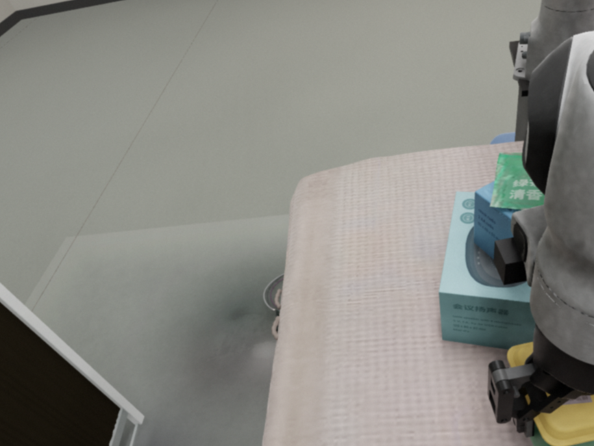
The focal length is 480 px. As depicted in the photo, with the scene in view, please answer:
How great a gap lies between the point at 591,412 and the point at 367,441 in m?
0.229

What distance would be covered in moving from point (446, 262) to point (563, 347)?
9.61 inches

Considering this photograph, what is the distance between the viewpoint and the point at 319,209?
2.598ft

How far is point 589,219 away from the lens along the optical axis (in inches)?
8.56

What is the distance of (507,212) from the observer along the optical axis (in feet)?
1.493

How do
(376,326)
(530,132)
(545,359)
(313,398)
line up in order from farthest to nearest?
(376,326) > (313,398) > (545,359) > (530,132)

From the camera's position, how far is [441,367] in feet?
1.789

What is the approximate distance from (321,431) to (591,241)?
0.396 metres

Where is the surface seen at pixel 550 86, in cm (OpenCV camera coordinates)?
(15.0, -8.0, 27.3)

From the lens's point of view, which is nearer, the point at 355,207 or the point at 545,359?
the point at 545,359

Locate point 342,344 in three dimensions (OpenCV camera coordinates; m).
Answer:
(0.058, 0.152, 0.601)

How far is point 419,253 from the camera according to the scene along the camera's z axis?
672 mm

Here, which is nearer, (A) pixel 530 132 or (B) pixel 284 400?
(A) pixel 530 132

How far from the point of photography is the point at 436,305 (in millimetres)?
605

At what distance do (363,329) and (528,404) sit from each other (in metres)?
0.245

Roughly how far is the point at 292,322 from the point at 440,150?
1.322ft

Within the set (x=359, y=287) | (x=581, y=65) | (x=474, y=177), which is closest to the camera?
(x=581, y=65)

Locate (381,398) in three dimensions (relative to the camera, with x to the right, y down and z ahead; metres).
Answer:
(0.096, 0.198, 0.538)

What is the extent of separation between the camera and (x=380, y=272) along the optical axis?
667 millimetres

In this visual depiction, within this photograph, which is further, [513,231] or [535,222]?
[513,231]

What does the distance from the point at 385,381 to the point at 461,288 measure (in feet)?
0.472

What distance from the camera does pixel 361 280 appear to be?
0.665 meters

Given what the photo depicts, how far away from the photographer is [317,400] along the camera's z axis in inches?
21.96
